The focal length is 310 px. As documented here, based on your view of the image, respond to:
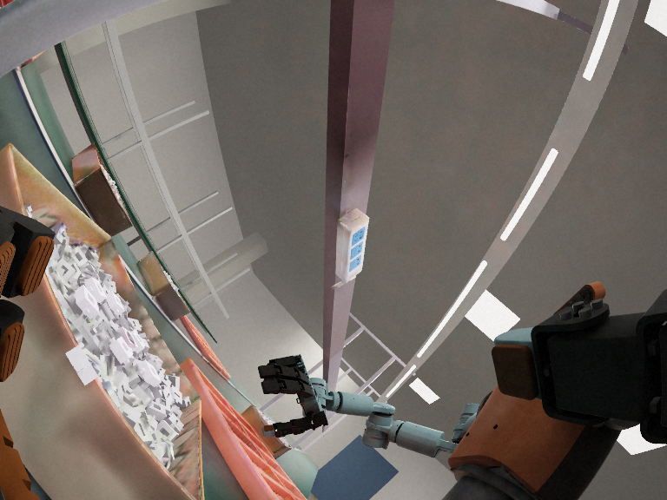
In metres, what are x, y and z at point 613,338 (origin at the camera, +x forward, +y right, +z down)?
(0.050, 0.064, 0.020)

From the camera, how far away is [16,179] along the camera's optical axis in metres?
0.092

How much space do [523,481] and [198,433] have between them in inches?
15.21

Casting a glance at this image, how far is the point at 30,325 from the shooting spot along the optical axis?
3.41 inches

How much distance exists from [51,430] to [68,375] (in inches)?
1.21

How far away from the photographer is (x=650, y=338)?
42 mm

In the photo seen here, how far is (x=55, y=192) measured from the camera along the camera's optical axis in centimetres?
15.1

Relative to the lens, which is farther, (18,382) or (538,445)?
(538,445)

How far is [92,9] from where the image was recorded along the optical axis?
0.364 ft

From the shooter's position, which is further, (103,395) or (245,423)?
(245,423)

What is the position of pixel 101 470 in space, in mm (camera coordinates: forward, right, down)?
(85, -101, 95)

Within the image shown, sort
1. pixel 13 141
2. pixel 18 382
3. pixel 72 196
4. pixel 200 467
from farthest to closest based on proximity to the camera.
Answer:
pixel 72 196 > pixel 13 141 > pixel 200 467 > pixel 18 382

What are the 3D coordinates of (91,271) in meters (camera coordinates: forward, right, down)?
(0.205, -0.199, 0.018)

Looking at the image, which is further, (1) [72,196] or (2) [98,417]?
(1) [72,196]

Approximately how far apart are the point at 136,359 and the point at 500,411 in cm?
48.4

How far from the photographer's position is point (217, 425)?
48.8 centimetres

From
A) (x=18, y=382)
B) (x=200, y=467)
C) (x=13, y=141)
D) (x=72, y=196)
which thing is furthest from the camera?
(x=72, y=196)

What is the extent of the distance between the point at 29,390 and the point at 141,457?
0.196ft

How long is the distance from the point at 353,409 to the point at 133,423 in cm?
78.4

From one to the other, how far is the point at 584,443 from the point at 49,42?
0.661 meters

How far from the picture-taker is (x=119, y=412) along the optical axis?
0.096 metres

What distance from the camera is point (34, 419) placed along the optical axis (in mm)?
78

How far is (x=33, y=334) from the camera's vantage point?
0.284 ft
